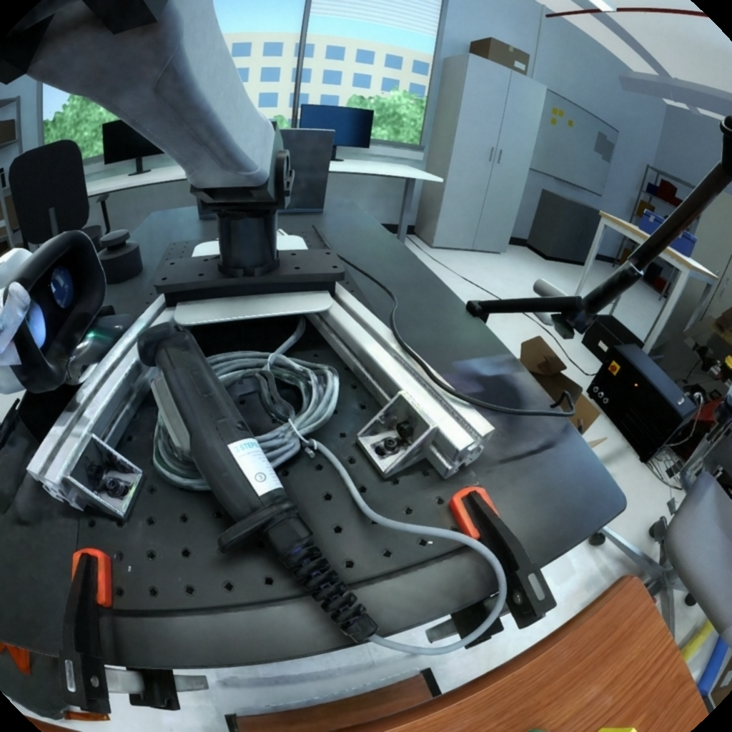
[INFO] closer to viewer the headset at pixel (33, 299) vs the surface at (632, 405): The headset at pixel (33, 299).
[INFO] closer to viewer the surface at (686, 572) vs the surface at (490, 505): The surface at (490, 505).
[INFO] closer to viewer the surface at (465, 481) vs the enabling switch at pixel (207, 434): The enabling switch at pixel (207, 434).
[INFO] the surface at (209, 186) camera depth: 21.7 cm.
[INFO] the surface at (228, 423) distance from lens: 20.0 cm.
